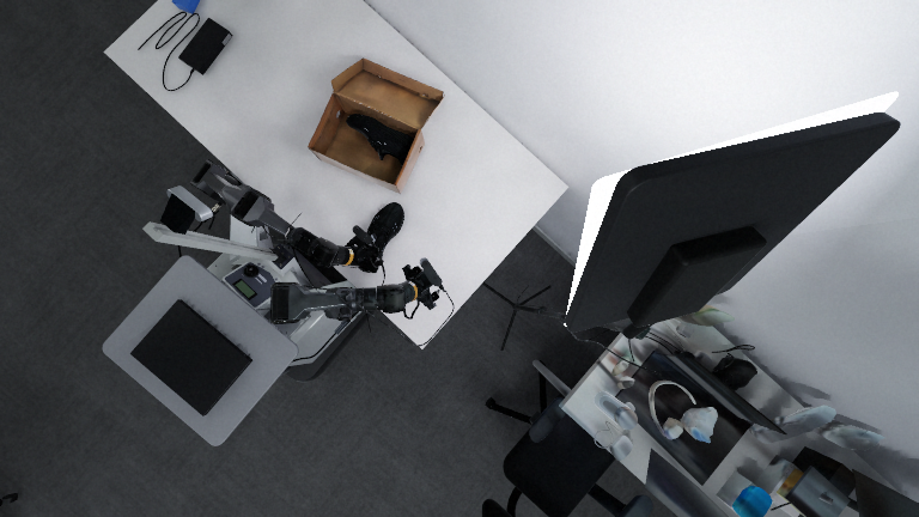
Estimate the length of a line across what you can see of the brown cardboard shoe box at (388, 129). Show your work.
Actual span ≈ 34.4 cm
Opposite edges: (328, 103), (424, 144)
Span in the image = √((424 − 328)² + (144 − 103)²) = 104 px
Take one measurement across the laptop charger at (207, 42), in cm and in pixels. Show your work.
Actual span ≈ 18.6 cm
Opposite edges: (190, 66), (221, 25)
Span in the image = √((221 − 190)² + (66 − 25)²) = 51 px
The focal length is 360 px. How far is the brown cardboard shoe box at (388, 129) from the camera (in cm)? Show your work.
Depth = focal length × actual span ÷ span in the image = 360 × 34.4 ÷ 104 = 119.1 cm
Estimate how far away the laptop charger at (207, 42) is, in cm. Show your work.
Depth = focal length × actual span ÷ span in the image = 360 × 18.6 ÷ 51 = 131.3 cm
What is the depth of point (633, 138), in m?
0.89
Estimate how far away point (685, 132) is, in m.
0.76
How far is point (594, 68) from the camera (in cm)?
80.6
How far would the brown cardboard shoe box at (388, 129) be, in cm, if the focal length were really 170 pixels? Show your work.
Depth = focal length × actual span ÷ span in the image = 170 × 34.4 ÷ 104 = 56.2 cm
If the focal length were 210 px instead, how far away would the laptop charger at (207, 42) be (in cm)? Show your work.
Depth = focal length × actual span ÷ span in the image = 210 × 18.6 ÷ 51 = 76.6 cm
